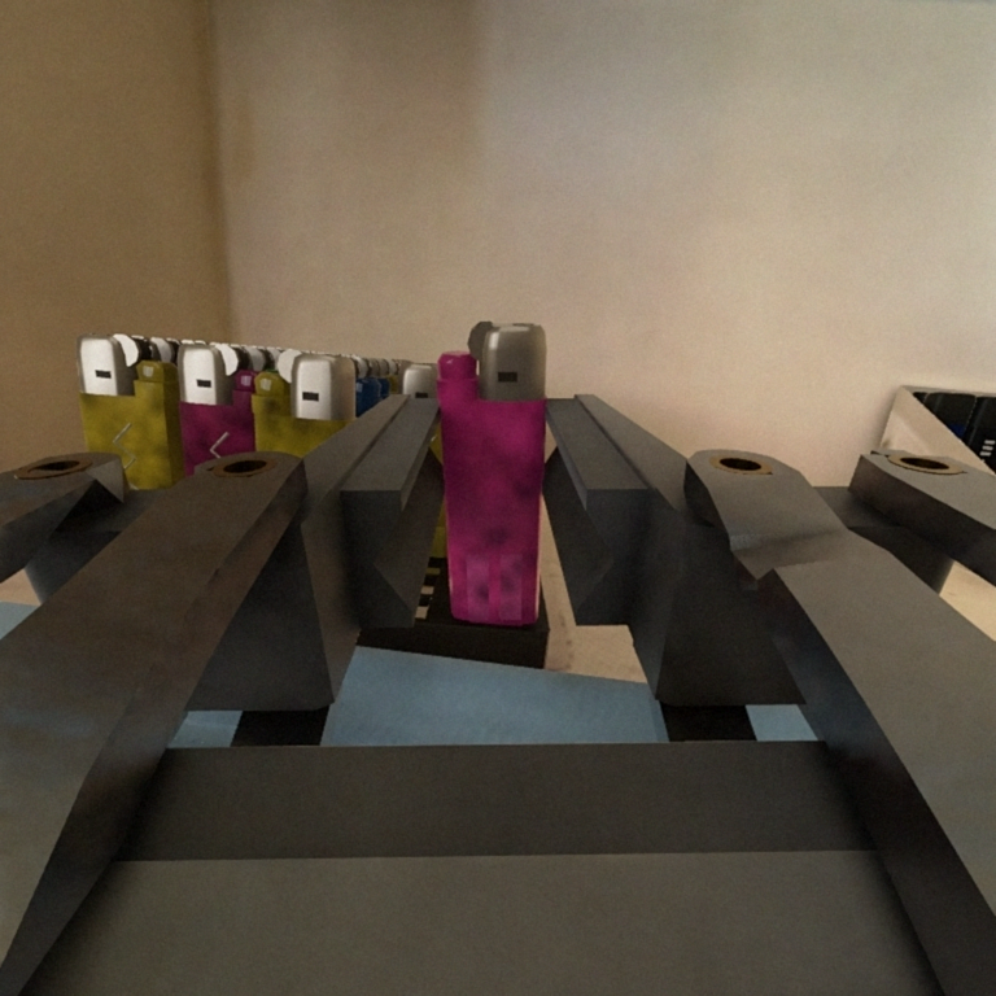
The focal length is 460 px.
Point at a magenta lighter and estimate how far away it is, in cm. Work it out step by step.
Pixel: (505, 438)
Opposite edges: (443, 474), (544, 474)
Span in the image = 544 - 443 = 101 px
Actual span ~ 2.3 cm
Depth = focal length * actual span / span in the image = 460 * 2.3 / 101 = 10.5 cm
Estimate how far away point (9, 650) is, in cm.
2.3
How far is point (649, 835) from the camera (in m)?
0.019
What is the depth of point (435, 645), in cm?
12.2
